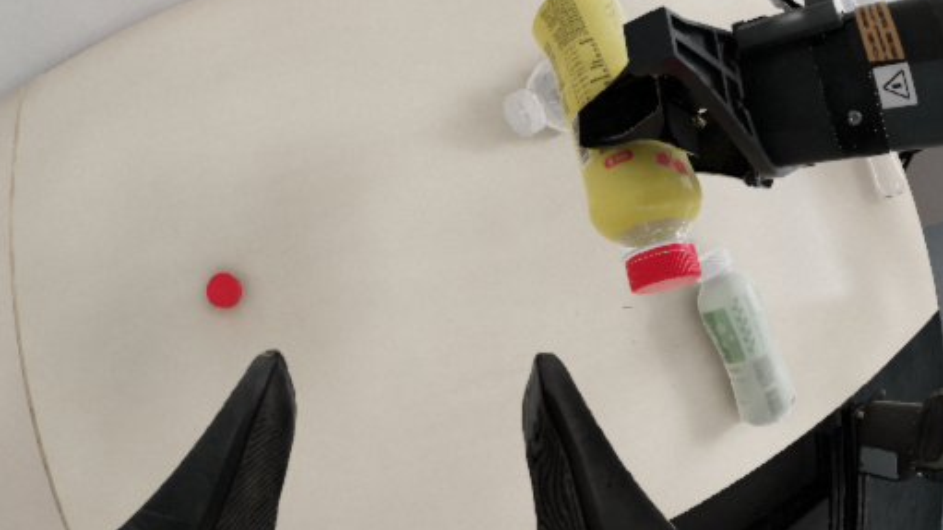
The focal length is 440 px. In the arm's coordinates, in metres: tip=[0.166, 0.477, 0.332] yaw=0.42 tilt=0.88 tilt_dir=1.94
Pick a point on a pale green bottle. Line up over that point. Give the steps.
Pale green bottle: at (768, 396)
Spot straight below the gripper: (403, 361)
Offset right in the image ≈ 0.328 m
Offset up in the image ≈ -0.043 m
Image right, in the arm's axes = (cos(yaw), sin(yaw)) = (cos(0.42), sin(0.42)) = (0.913, 0.408)
Image up, in the arm's axes = (-sin(yaw), cos(yaw)) = (-0.408, 0.913)
Move = offset right × image right + offset up × image up = 0.328 × (0.913, 0.408) + (-0.043) × (-0.408, 0.913) = (0.317, 0.095) m
Target = tip + move = (0.166, 0.477) + (0.317, 0.095) = (0.483, 0.572) m
Length of the move = √(0.317² + 0.095²) = 0.331 m
Lined up before the move (within 0.02 m)? 0.331 ≥ 0.02, so no
